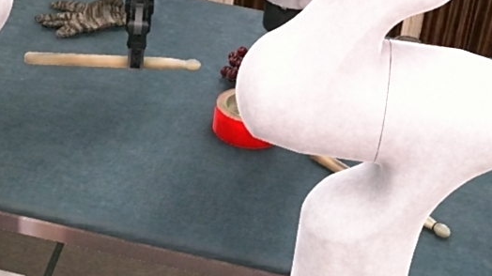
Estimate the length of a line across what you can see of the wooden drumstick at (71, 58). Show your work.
Physical span: about 13.9 cm
Edges: (24, 57), (127, 61)
Span in the image = sqrt((127 - 24)^2 + (61 - 57)^2) = 103 px
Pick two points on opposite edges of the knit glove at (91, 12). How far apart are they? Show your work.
Physical span: about 13.1 cm
Edges: (51, 28), (122, 0)
Span in the image = sqrt((122 - 51)^2 + (28 - 0)^2) = 76 px
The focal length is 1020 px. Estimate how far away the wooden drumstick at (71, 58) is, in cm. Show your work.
Depth = focal length * physical span / span in the image = 1020 * 13.9 / 103 = 137.7 cm
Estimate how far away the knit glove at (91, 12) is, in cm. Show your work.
Depth = focal length * physical span / span in the image = 1020 * 13.1 / 76 = 175.8 cm
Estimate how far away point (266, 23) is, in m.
1.340
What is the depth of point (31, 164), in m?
1.322
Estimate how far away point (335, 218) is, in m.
0.911
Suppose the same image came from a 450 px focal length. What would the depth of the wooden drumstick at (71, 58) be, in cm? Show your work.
Depth = focal length * physical span / span in the image = 450 * 13.9 / 103 = 60.7 cm
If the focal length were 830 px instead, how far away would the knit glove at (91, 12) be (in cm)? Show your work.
Depth = focal length * physical span / span in the image = 830 * 13.1 / 76 = 143.1 cm
